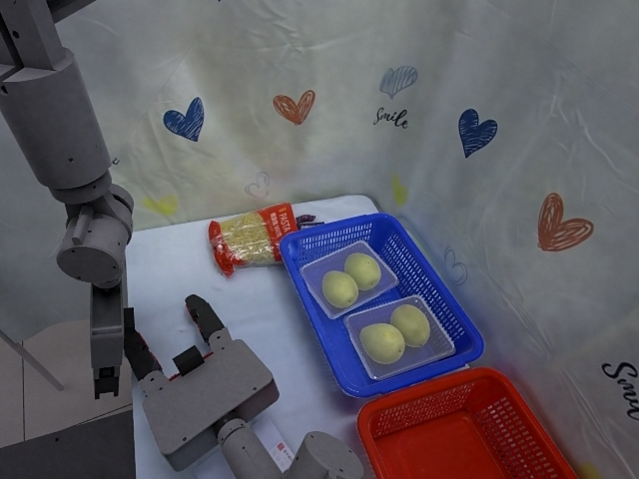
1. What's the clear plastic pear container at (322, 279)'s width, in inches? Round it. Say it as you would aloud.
Six inches.
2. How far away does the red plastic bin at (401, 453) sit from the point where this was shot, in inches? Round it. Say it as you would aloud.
Twenty-six inches.
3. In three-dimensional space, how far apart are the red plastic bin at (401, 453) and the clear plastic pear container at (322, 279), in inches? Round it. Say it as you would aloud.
Thirteen inches.
